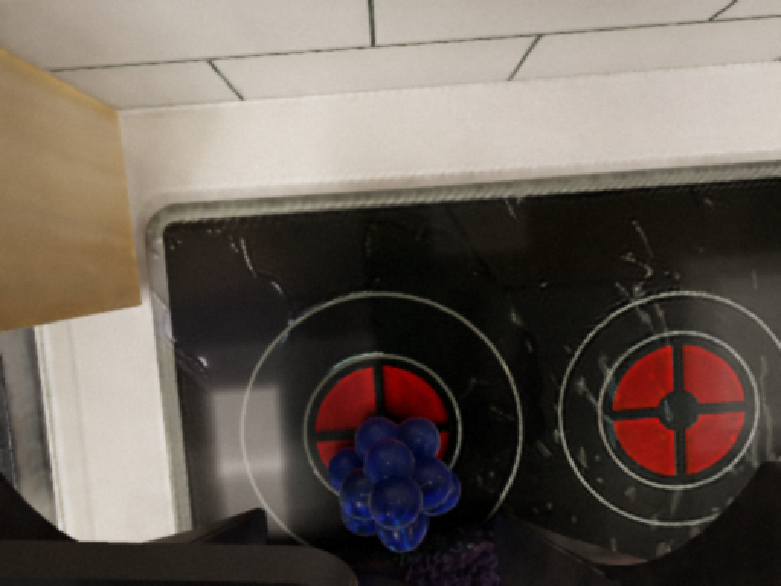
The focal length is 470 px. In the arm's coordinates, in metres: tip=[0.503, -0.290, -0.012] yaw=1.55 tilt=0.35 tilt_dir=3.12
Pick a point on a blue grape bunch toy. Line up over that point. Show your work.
Blue grape bunch toy: pixel (376, 486)
Spot straight below the gripper: (381, 507)
Offset right in the image: about -0.001 m
Offset up in the image: about 0.009 m
Image right, in the arm's axes = (cos(yaw), sin(yaw)) = (cos(1.55), sin(1.55)) = (0.021, 1.000)
Image up, in the arm's axes = (-sin(yaw), cos(yaw)) = (-1.000, 0.021)
Move = offset right * image right + offset up * image up = -0.001 * (0.021, 1.000) + 0.009 * (-1.000, 0.021) = (-0.009, -0.001) m
Goal = tip + move = (0.503, -0.290) + (-0.009, -0.001) = (0.494, -0.291) m
Distance to move = sqrt((-0.009)^2 + (-0.001)^2) = 0.009 m
Already lined up (within 0.02 m)? 0.009 < 0.02, so yes
